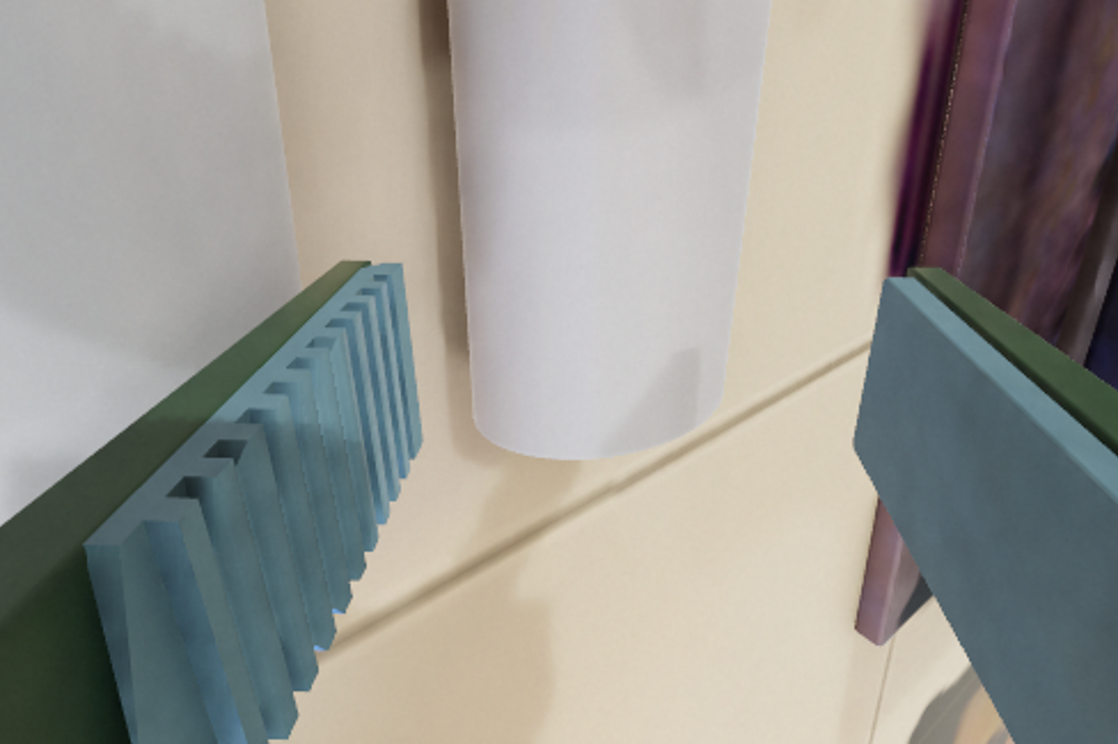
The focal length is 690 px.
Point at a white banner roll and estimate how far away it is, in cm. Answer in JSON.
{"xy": [569, 111], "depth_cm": 9.6}
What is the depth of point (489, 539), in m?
0.166
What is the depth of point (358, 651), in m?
0.152
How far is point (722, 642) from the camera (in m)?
0.262
